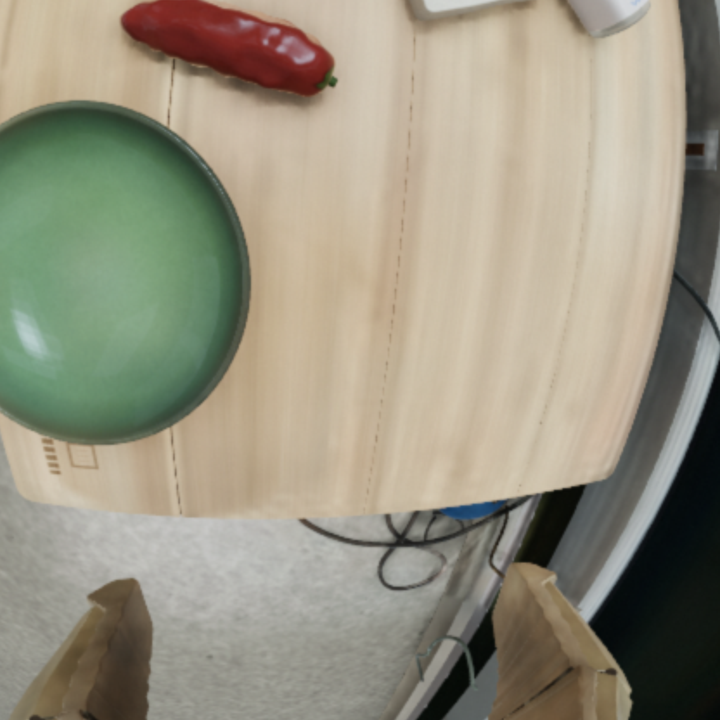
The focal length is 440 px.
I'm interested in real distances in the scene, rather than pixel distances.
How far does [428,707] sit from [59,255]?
6.630 feet

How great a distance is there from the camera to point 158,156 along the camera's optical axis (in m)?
0.196

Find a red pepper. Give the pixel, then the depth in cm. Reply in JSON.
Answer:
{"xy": [217, 28], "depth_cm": 17.9}

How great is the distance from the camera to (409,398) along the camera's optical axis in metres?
0.336

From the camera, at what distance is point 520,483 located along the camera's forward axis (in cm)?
41.2

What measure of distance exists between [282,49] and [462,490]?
14.90 inches

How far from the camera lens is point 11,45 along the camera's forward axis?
16.3cm

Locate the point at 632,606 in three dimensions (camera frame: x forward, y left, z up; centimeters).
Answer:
(67.4, -56.4, -50.3)

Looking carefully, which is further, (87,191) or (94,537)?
(94,537)

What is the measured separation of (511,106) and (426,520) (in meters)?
0.964

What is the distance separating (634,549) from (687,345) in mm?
403

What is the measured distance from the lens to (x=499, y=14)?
9.44 inches

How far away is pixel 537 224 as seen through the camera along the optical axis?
309 millimetres

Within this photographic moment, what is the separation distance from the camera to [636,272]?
0.356m

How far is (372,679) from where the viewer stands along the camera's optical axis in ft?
4.471

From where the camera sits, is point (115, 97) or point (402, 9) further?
point (402, 9)

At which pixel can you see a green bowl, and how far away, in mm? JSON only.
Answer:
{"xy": [87, 282], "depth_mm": 235}

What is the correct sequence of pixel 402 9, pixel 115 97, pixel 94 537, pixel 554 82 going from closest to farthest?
pixel 115 97
pixel 402 9
pixel 554 82
pixel 94 537

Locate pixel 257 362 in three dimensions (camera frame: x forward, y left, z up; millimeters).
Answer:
(294, 71, -2)
